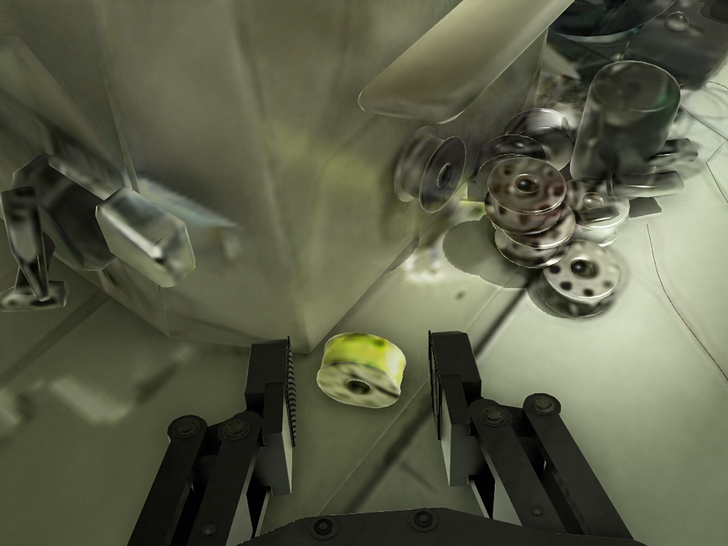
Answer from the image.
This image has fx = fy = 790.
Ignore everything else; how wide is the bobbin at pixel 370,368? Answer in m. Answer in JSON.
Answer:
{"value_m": 0.019}
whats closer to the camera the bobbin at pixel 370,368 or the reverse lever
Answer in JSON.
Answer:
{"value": "reverse lever"}
